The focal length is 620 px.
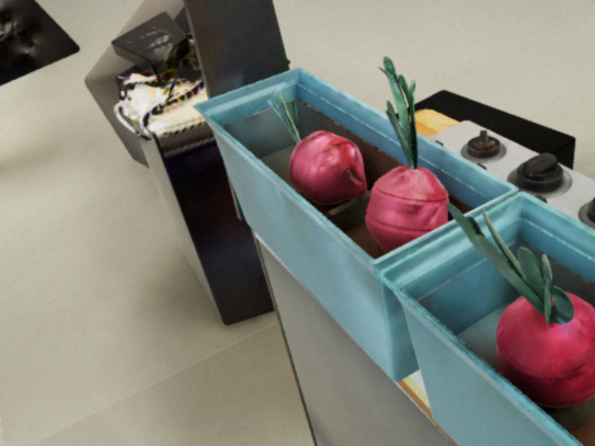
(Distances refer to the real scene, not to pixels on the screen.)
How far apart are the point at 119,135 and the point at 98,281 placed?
1.962ft

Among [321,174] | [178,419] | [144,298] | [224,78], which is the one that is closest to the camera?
[321,174]

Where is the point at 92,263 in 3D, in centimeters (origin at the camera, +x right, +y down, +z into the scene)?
(-53.2, 10.6, 164.2)

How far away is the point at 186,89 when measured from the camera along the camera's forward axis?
1.175 m

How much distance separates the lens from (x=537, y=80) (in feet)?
6.529

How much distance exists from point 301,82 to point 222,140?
0.091 metres

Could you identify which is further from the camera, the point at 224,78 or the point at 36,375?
the point at 36,375

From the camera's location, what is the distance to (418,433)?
50.0 centimetres

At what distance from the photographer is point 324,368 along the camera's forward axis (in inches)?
26.66

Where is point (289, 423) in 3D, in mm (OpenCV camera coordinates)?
(-14, 364, 1127)

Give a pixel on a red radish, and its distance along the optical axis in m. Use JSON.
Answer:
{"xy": [335, 175], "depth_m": 0.423}

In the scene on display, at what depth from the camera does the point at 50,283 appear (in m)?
1.608

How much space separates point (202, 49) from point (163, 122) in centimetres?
56.0

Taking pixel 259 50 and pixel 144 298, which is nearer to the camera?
pixel 259 50

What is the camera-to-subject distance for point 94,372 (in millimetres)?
1326

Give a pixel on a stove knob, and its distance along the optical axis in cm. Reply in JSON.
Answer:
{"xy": [541, 169], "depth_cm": 58.1}

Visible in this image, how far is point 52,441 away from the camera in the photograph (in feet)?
3.946

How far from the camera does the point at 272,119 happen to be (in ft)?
1.765

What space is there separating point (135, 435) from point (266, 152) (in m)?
0.823
